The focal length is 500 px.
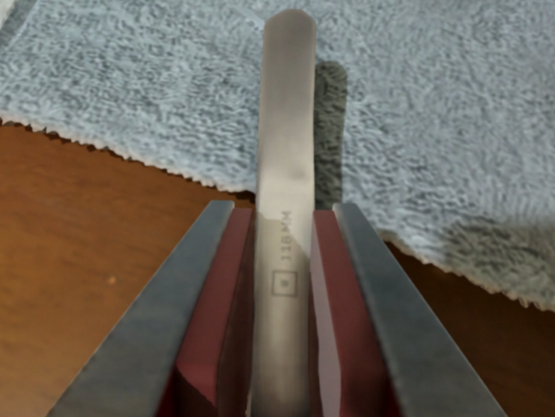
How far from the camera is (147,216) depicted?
0.12m

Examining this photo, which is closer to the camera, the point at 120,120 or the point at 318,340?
the point at 318,340

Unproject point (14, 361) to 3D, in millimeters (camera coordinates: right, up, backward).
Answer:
(-56, -32, -103)

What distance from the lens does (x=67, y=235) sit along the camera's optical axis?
0.377 ft

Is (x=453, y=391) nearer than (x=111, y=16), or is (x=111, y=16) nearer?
(x=453, y=391)

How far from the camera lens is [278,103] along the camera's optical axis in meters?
0.09

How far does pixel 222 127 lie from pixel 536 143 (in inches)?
2.74

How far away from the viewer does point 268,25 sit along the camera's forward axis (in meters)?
0.10

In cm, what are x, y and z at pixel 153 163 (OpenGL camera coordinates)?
(-2.6, 0.9, -10.5)

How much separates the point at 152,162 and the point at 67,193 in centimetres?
2.8

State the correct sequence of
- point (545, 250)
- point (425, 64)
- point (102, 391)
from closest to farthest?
point (102, 391) < point (545, 250) < point (425, 64)

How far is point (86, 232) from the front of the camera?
0.12 metres

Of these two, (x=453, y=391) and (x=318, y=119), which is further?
(x=318, y=119)

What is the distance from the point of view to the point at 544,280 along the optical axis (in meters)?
0.10

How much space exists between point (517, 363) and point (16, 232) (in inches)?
4.48

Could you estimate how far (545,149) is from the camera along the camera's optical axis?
113mm

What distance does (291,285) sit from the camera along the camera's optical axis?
0.255ft

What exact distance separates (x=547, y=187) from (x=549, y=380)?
0.132 ft

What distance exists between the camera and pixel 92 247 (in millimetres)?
114

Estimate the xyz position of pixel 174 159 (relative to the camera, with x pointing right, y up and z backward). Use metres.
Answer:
(-0.022, 0.010, -0.106)

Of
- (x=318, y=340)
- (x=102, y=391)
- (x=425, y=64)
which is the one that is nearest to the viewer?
(x=102, y=391)

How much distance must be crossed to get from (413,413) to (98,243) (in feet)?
0.32
